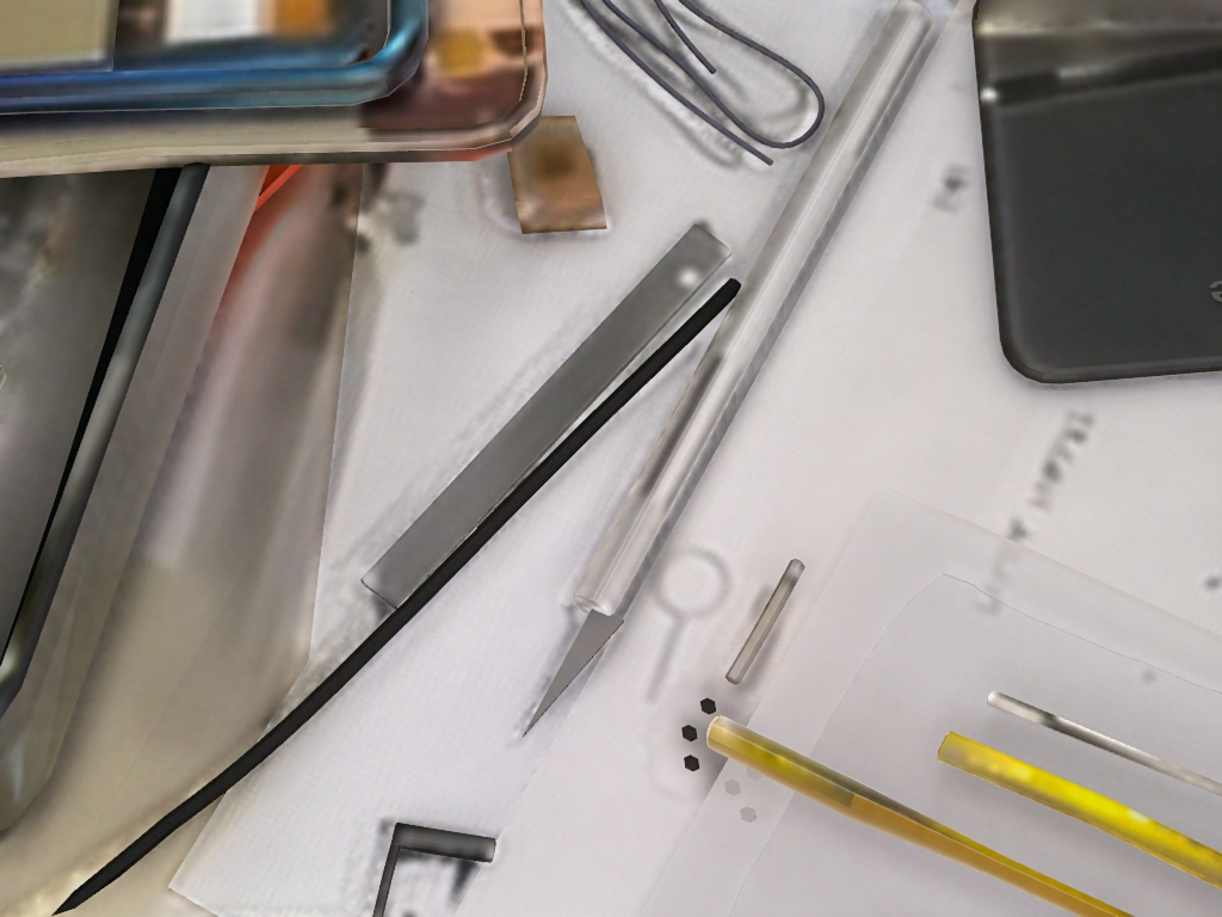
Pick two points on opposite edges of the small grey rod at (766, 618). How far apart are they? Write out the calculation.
Actual size: about 2.3 cm
Opposite edges: (731, 682), (799, 561)
Apparent size = sqrt((799 - 731)^2 + (682 - 561)^2) = 139 px
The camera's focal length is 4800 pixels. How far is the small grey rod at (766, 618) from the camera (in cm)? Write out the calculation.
Distance from the camera = focal length * actual size / apparent size = 4800 * 2.3 / 139 = 79.4 cm
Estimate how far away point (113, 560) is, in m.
0.746
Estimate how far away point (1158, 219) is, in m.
0.777
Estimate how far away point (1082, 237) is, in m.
0.776
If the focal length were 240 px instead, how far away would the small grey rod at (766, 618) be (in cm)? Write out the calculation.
Distance from the camera = focal length * actual size / apparent size = 240 * 2.3 / 139 = 4.0 cm
